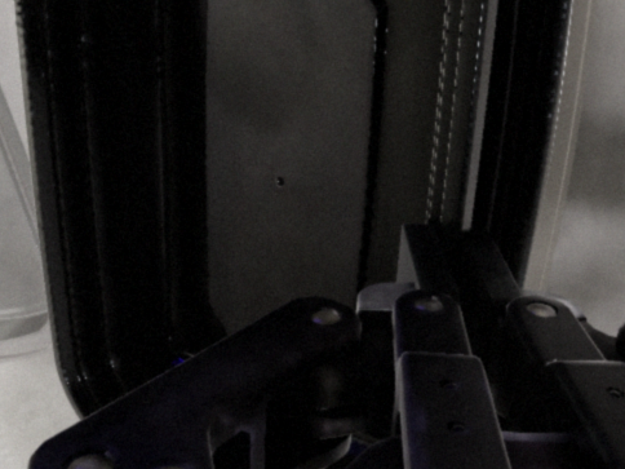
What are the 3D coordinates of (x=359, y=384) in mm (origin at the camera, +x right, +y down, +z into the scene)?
(8, 26, 123)

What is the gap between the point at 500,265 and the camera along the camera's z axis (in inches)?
5.86

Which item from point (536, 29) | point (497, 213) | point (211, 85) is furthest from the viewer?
point (211, 85)

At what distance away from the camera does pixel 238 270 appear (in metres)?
0.25

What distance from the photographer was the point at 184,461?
0.286 feet

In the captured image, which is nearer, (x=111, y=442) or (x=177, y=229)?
(x=111, y=442)

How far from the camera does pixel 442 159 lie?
15.9 centimetres

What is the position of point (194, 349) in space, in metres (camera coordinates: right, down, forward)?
(-0.047, 0.045, 0.286)

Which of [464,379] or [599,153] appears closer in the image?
[464,379]

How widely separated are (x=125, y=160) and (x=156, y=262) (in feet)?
0.14

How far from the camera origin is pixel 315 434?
0.12m

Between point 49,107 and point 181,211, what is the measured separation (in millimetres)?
59

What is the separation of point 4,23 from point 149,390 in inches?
11.58

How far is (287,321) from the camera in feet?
0.39

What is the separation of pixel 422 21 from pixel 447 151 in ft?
0.16

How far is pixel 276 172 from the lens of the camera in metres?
0.23

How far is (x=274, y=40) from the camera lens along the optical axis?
21.6cm

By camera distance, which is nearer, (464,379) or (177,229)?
(464,379)

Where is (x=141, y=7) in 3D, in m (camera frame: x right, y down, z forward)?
(-0.056, -0.074, 0.236)

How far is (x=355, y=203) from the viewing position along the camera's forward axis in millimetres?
217

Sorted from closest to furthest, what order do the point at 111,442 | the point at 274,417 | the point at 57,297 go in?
the point at 111,442 < the point at 274,417 < the point at 57,297

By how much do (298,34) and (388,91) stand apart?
0.105 ft

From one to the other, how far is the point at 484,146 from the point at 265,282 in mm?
87
